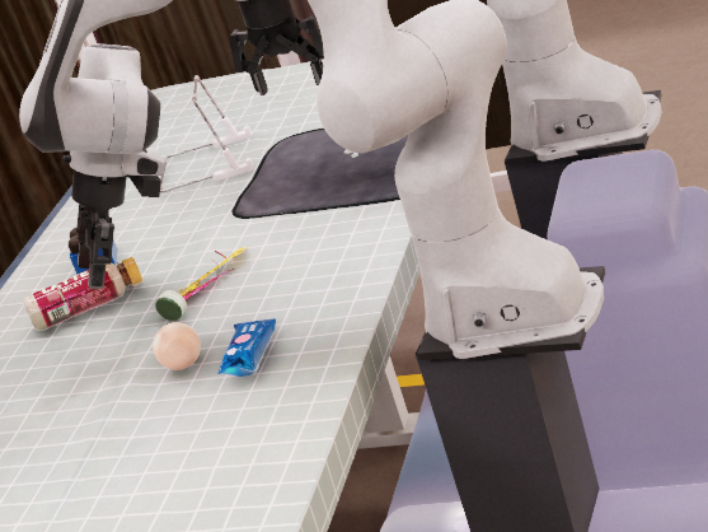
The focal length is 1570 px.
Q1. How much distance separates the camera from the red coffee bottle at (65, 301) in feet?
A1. 7.4 feet.

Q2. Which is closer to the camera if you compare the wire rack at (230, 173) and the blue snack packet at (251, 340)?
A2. The blue snack packet.

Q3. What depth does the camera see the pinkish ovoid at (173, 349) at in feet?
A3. 6.6 feet.

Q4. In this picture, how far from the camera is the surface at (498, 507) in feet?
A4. 6.7 feet.

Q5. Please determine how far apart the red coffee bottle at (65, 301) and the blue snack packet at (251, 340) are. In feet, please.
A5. 1.2 feet.

